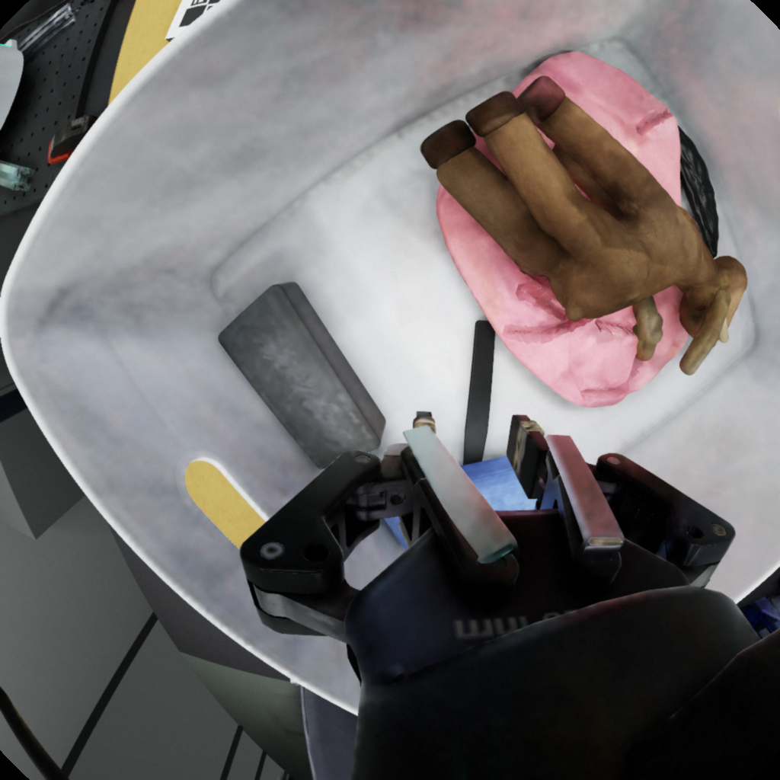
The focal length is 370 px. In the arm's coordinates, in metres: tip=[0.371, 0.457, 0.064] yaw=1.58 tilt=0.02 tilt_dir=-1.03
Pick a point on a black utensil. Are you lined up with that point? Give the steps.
Black utensil: at (481, 329)
Where the gripper would land: (455, 384)
Offset right in the image ~ 0.013 m
Offset up in the image ~ 0.038 m
Image right, in the arm's axes = (cos(yaw), sin(yaw)) = (cos(1.58), sin(1.58)) = (-0.009, 1.000)
Image up, in the arm's axes = (-sin(yaw), cos(yaw)) = (-1.000, -0.009)
Move = offset right * image right + offset up * image up = 0.013 * (-0.009, 1.000) + 0.038 * (-1.000, -0.009) = (-0.038, 0.013) m
Goal = tip + move = (0.371, 0.457) + (-0.038, 0.013) = (0.333, 0.470) m
Distance to move = sqrt((-0.038)**2 + 0.013**2) = 0.040 m
Lined up (within 0.02 m)? 0.040 >= 0.02, so no
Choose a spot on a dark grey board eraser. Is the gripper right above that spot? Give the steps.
Dark grey board eraser: at (309, 370)
Where the gripper would land: (455, 384)
Offset right in the image ~ -0.086 m
Offset up in the image ~ 0.016 m
Image right, in the arm's axes = (cos(yaw), sin(yaw)) = (cos(1.58), sin(1.58)) = (-0.009, 1.000)
Image up, in the arm's axes = (-sin(yaw), cos(yaw)) = (-1.000, -0.009)
Move = offset right * image right + offset up * image up = -0.086 * (-0.009, 1.000) + 0.016 * (-1.000, -0.009) = (-0.015, -0.086) m
Goal = tip + move = (0.371, 0.457) + (-0.015, -0.086) = (0.356, 0.371) m
Distance to move = sqrt((-0.015)**2 + (-0.086)**2) = 0.087 m
Lined up (within 0.02 m)? 0.087 >= 0.02, so no
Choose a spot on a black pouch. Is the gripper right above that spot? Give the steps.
Black pouch: at (704, 215)
Where the gripper would land: (455, 384)
Offset right in the image ~ 0.176 m
Offset up in the image ~ 0.137 m
Image right, in the arm's axes = (cos(yaw), sin(yaw)) = (cos(1.58), sin(1.58)) = (-0.009, 1.000)
Image up, in the arm's axes = (-sin(yaw), cos(yaw)) = (-1.000, -0.009)
Move = offset right * image right + offset up * image up = 0.176 * (-0.009, 1.000) + 0.137 * (-1.000, -0.009) = (-0.139, 0.175) m
Goal = tip + move = (0.371, 0.457) + (-0.139, 0.175) = (0.232, 0.632) m
Distance to move = sqrt((-0.139)**2 + 0.175**2) = 0.223 m
Lined up (within 0.02 m)? 0.223 >= 0.02, so no
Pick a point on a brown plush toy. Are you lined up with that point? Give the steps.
Brown plush toy: at (628, 204)
Where the gripper would land: (455, 384)
Offset right in the image ~ 0.078 m
Offset up in the image ~ 0.116 m
Image right, in the arm's axes = (cos(yaw), sin(yaw)) = (cos(1.58), sin(1.58)) = (-0.009, 1.000)
Image up, in the arm's axes = (-sin(yaw), cos(yaw)) = (-1.000, -0.009)
Move = offset right * image right + offset up * image up = 0.078 * (-0.009, 1.000) + 0.116 * (-1.000, -0.009) = (-0.117, 0.077) m
Goal = tip + move = (0.371, 0.457) + (-0.117, 0.077) = (0.254, 0.534) m
Distance to move = sqrt((-0.117)**2 + 0.077**2) = 0.140 m
Lined up (within 0.02 m)? 0.140 >= 0.02, so no
